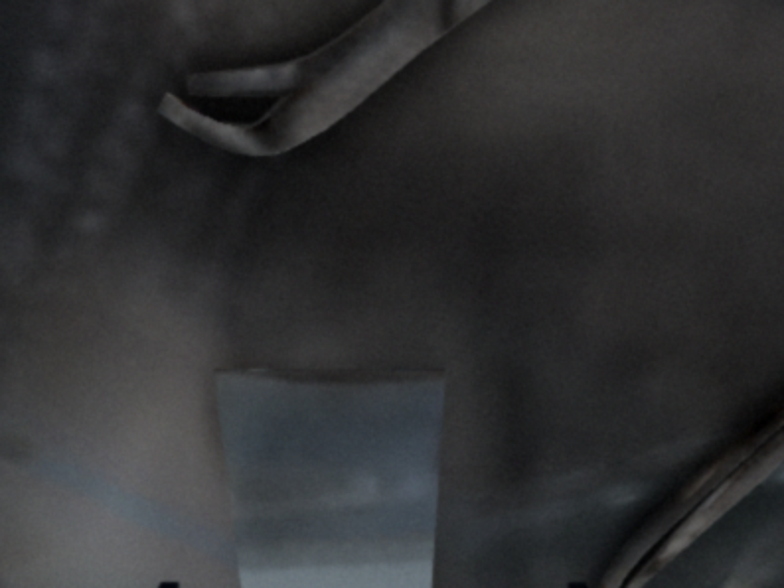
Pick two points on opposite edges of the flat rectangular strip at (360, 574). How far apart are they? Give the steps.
True span ≈ 5.0 cm
Endpoints: (238, 574), (431, 574)
Apparent span = 431 - 238 = 193 px
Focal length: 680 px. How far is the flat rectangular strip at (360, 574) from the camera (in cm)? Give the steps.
Depth = focal length × true span / apparent span = 680 × 5.0 / 193 = 17.6 cm
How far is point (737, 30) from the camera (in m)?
0.113
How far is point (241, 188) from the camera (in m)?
0.126
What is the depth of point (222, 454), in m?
0.157
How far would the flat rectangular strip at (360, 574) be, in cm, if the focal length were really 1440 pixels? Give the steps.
Depth = focal length × true span / apparent span = 1440 × 5.0 / 193 = 37.3 cm
